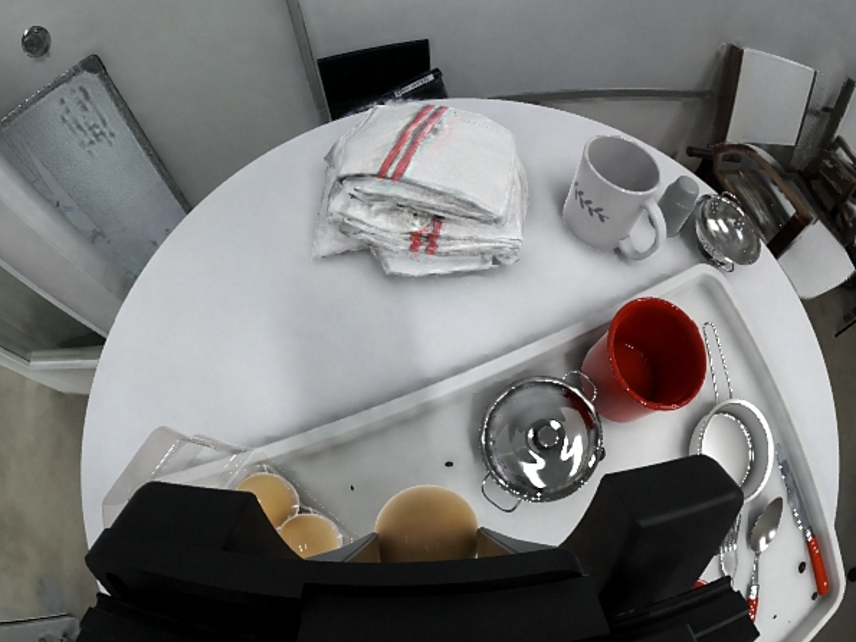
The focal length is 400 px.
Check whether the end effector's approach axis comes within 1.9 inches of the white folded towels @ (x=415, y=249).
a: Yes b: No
b
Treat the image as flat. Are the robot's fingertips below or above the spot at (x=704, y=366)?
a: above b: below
b
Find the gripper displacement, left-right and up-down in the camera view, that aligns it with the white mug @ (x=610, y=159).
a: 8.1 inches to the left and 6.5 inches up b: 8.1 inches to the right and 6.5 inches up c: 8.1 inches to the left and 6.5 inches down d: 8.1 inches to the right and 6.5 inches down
b
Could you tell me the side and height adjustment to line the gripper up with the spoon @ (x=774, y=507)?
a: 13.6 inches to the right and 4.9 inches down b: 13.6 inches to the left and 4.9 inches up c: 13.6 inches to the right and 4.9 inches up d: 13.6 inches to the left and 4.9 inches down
a
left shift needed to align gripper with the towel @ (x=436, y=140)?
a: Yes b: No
b
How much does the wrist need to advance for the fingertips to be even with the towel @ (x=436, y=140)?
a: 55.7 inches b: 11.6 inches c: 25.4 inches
b
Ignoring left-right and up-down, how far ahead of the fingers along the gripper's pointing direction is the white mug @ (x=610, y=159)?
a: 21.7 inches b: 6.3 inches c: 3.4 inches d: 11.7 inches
d
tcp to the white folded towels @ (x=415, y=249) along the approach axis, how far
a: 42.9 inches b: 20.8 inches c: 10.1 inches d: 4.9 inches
c
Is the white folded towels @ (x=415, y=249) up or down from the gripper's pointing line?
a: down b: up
b
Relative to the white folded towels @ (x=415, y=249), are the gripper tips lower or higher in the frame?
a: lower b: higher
a
